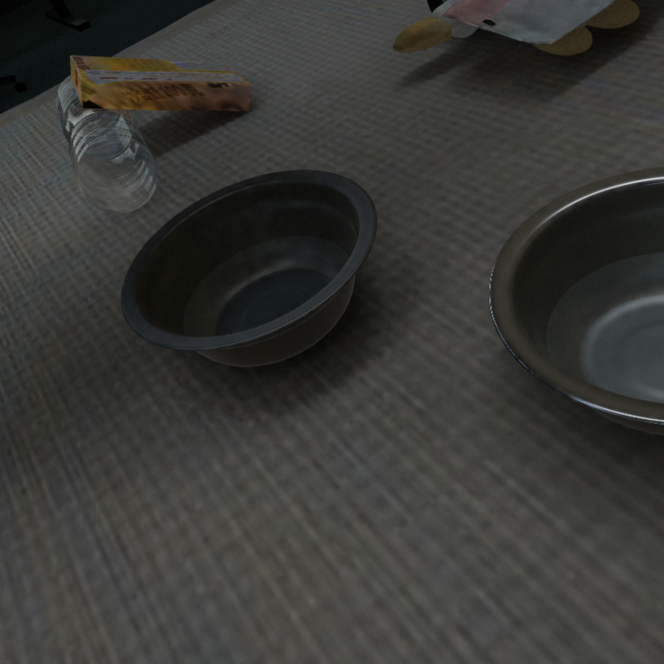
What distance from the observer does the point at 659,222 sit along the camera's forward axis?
293 mm

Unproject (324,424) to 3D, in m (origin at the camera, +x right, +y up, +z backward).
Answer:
(-0.003, -0.042, -0.309)

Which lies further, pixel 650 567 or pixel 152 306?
pixel 152 306

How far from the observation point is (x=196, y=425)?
331 mm

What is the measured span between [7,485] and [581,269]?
296 millimetres

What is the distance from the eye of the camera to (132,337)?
396 mm

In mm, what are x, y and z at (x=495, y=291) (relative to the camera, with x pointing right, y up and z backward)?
(65, 16, -267)

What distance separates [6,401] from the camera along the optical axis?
0.389 m

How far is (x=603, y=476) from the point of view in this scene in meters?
0.253

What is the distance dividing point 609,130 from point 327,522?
28.8 centimetres

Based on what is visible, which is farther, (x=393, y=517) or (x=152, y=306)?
(x=152, y=306)

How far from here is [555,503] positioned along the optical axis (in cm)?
25.1

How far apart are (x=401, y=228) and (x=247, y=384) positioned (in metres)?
0.131

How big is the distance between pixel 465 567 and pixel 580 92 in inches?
12.98

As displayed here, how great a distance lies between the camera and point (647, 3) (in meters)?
0.497

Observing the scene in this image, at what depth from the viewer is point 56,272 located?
1.557 ft

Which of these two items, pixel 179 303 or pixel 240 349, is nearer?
pixel 240 349

